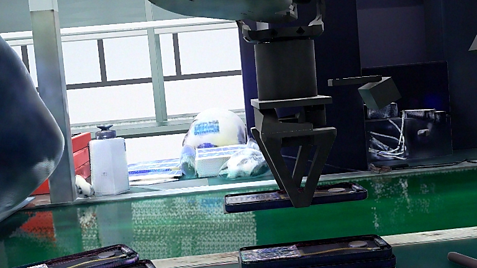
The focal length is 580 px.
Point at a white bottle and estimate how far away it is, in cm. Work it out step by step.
Position in the image: (101, 167)
Edge pixels: (106, 139), (111, 195)
Size in pixels = √((111 - 106)² + (195 - 139)²) = 56 px
Real size ≈ 10.4 cm
Depth = focal length · real size / size in pixels = 580 · 10.4 / 56 = 107.7 cm
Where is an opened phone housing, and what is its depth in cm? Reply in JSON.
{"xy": [264, 201], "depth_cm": 54.5}
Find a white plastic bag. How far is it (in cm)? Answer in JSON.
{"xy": [204, 154], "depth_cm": 127.7}
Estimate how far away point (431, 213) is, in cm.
75.4
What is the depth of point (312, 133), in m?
0.52
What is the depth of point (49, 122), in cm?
93.8
